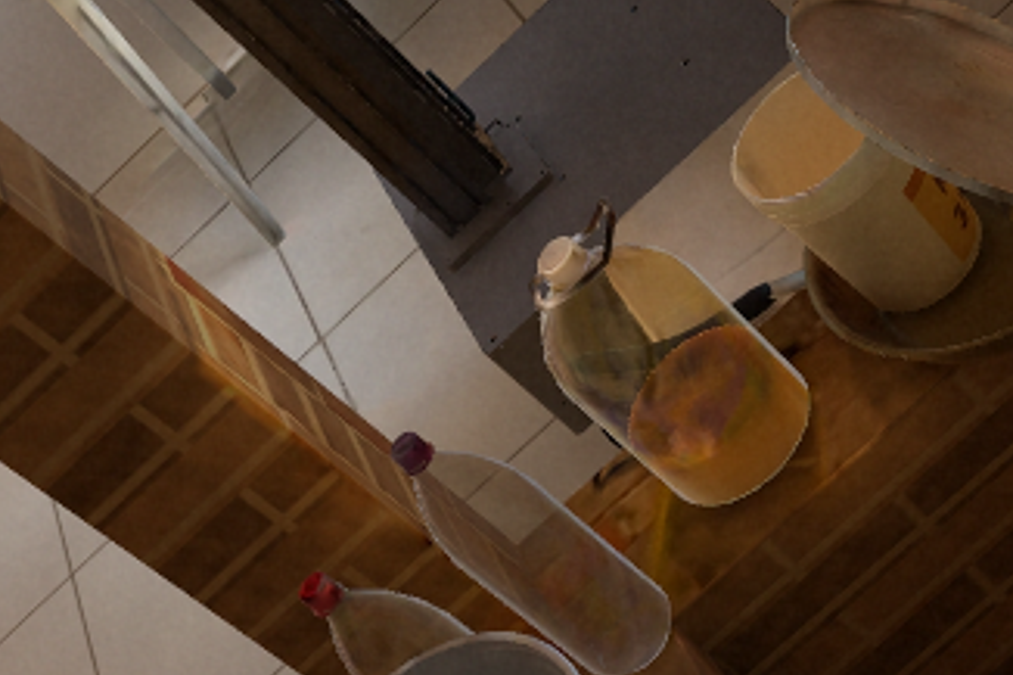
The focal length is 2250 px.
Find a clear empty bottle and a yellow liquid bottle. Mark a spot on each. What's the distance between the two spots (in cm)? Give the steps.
Clear empty bottle: at (629, 614), depth ≈ 200.5 cm
Yellow liquid bottle: at (753, 409), depth ≈ 202.9 cm
Offset across the image ≈ 21.5 cm
Depth offset = 202.9 - 200.5 = 2.4 cm
Total distance = √(offset across the image² + depth offset²) = √(21.5² + 2.4²) = 21.6 cm
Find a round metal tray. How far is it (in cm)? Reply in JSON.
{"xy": [918, 88], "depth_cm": 197.0}
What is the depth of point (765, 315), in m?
2.26
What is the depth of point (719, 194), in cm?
240.8
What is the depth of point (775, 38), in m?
2.83
